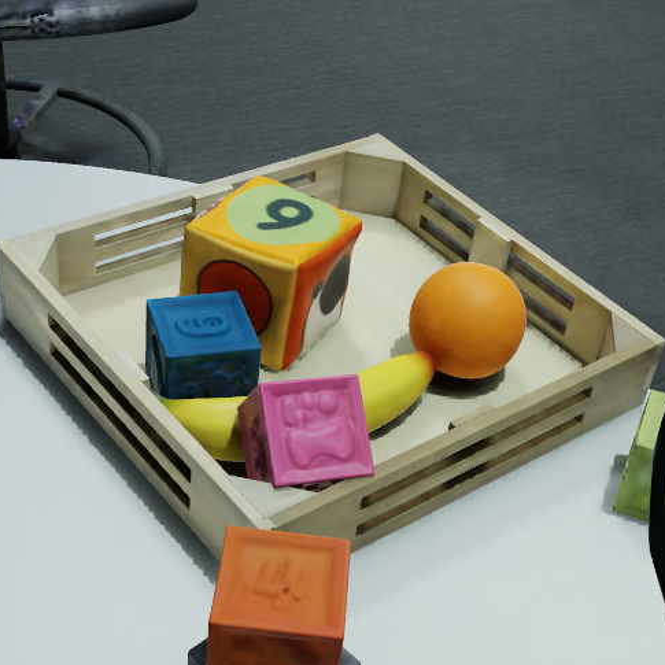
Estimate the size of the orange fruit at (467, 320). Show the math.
Actual span ≈ 6.9 cm
Opposite edges: (449, 374), (486, 264)
Span in pixels = √((486 − 449)² + (374 − 264)²) = 116 px
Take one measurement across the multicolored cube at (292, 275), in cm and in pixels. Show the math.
Actual span ≈ 11.0 cm
Opposite edges: (209, 207), (341, 316)
Span in pixels = √((341 − 209)² + (316 − 207)²) = 171 px
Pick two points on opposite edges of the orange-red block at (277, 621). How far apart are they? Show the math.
Actual span ≈ 5.3 cm
Opposite edges: (210, 613), (345, 629)
Span in pixels = √((345 − 210)² + (629 − 613)²) = 136 px
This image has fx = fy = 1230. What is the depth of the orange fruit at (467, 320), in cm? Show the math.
Depth = focal length × actual span / span in pixels = 1230 × 6.9 / 116 = 73.2 cm
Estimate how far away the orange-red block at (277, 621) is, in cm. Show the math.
Depth = focal length × actual span / span in pixels = 1230 × 5.3 / 136 = 47.9 cm
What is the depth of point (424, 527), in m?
0.677
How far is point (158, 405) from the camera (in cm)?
64.6
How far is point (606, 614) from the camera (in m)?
0.646
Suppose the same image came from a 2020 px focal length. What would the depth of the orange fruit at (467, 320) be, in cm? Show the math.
Depth = focal length × actual span / span in pixels = 2020 × 6.9 / 116 = 120.2 cm
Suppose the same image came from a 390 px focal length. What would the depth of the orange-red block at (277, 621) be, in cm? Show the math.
Depth = focal length × actual span / span in pixels = 390 × 5.3 / 136 = 15.2 cm
